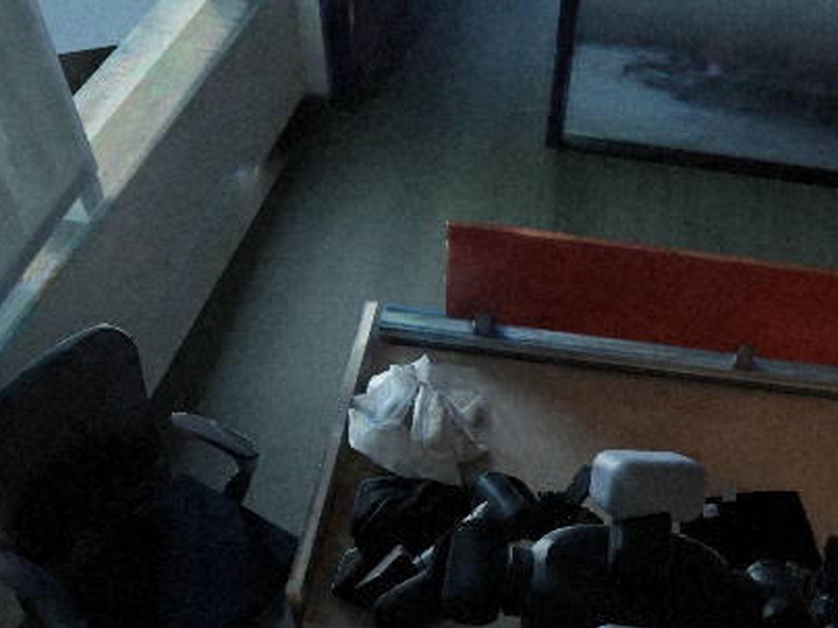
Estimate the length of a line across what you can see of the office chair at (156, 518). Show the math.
True span ≈ 56.6 cm
Opposite edges: (48, 627), (241, 435)
Apparent span = √((241 - 48)² + (627 - 435)²) = 272 px
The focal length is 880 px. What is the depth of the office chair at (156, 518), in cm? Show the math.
Distance from the camera = focal length × true span / apparent span = 880 × 56.6 / 272 = 183.1 cm
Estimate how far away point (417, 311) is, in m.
2.31
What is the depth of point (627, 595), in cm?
124.4
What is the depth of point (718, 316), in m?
2.20
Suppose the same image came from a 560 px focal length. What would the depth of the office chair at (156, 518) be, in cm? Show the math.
Distance from the camera = focal length × true span / apparent span = 560 × 56.6 / 272 = 116.5 cm
